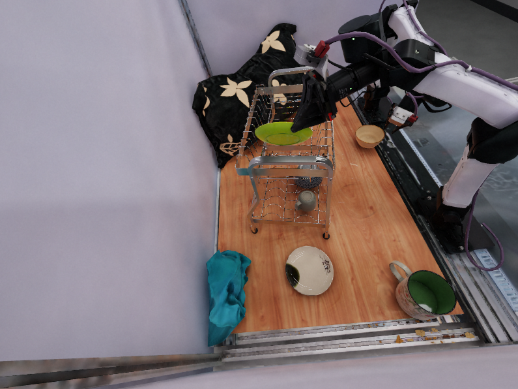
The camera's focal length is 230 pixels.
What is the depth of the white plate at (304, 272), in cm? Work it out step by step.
Real span ≈ 15.1 cm
Edges: (309, 246), (309, 295)
Apparent span = 295 - 246 = 49 px
Distance from the camera = focal length * real span / apparent span = 230 * 15.1 / 49 = 70.9 cm
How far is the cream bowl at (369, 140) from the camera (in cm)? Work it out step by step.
Real span ≈ 11.6 cm
Edges: (358, 142), (380, 128)
Apparent span = sqrt((380 - 358)^2 + (142 - 128)^2) = 26 px
Distance from the camera = focal length * real span / apparent span = 230 * 11.6 / 26 = 102.6 cm
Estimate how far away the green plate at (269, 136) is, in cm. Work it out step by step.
Real span ≈ 14.8 cm
Edges: (254, 133), (312, 133)
Apparent span = 312 - 254 = 58 px
Distance from the camera = focal length * real span / apparent span = 230 * 14.8 / 58 = 58.7 cm
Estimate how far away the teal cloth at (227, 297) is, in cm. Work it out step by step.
Real span ≈ 11.3 cm
Edges: (209, 298), (245, 297)
Apparent span = sqrt((245 - 209)^2 + (298 - 297)^2) = 36 px
Distance from the camera = focal length * real span / apparent span = 230 * 11.3 / 36 = 72.2 cm
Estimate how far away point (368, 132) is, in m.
1.019
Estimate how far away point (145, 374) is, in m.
0.373
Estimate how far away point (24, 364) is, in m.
0.220
